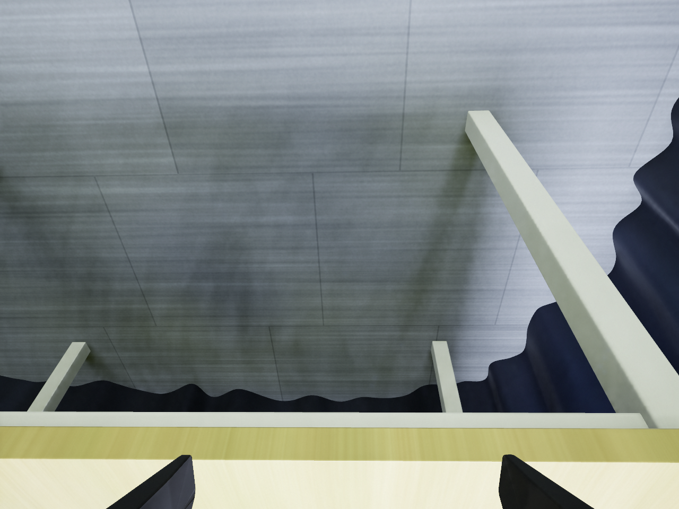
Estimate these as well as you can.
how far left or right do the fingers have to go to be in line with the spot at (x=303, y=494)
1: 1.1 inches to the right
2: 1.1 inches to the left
2
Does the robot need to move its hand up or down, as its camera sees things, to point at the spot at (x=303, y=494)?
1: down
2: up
1
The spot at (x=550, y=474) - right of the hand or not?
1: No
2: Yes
2
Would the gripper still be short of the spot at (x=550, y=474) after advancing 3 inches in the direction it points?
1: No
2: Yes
2
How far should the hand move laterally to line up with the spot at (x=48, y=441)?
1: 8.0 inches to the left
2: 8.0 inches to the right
1
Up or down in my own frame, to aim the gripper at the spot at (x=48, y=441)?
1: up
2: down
2
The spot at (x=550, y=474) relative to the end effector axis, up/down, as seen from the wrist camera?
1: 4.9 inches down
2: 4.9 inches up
1
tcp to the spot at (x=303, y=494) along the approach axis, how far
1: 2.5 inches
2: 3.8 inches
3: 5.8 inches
3
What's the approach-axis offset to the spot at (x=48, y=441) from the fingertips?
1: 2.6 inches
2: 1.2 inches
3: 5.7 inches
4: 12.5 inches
3
